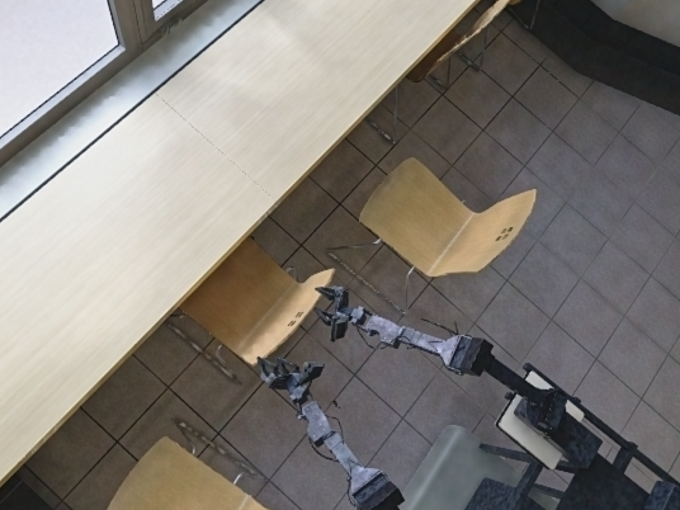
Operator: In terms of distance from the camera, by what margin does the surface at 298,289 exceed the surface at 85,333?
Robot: approximately 0.43 m
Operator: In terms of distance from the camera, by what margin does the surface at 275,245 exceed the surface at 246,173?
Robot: approximately 0.72 m
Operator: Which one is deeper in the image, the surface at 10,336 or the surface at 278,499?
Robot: the surface at 278,499
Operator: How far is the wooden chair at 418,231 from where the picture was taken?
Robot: approximately 2.41 m
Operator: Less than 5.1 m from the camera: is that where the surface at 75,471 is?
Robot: yes
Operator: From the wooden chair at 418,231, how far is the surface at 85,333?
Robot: approximately 1.36 m
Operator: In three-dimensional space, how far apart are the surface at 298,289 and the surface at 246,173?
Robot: approximately 0.49 m
